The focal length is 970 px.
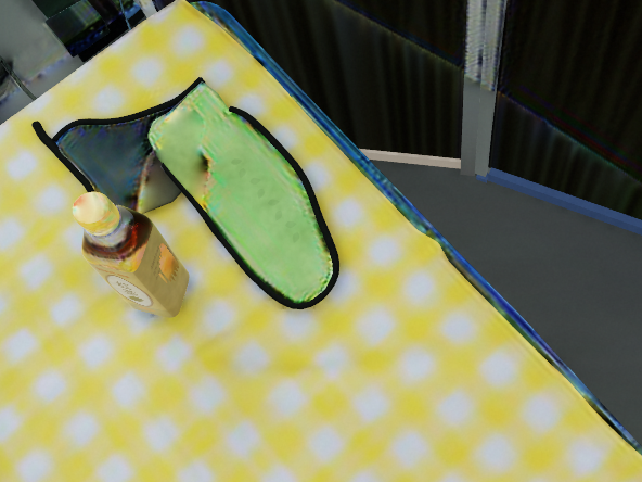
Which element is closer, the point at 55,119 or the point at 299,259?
the point at 299,259

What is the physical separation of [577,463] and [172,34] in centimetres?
59.6

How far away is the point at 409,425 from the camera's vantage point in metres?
0.867

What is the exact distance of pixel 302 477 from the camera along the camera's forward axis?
86.2 centimetres

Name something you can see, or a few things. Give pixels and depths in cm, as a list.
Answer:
- drink bottle [115,253]: 78.3 cm

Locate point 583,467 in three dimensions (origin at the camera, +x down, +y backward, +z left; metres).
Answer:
(0.195, -0.837, -0.227)

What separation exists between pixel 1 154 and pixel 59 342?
8.58 inches

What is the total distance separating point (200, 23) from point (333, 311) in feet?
1.161

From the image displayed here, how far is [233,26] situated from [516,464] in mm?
533

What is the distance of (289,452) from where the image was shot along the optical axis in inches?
34.29

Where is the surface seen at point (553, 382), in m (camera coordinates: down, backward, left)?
(0.126, -0.865, -0.207)

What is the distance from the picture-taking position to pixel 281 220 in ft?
3.054

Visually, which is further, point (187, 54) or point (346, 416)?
point (187, 54)

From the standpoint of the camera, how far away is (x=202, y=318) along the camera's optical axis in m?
0.924

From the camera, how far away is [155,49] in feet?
3.394

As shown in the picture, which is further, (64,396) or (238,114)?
(238,114)

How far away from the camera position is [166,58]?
40.52 inches

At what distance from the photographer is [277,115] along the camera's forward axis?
3.248 feet
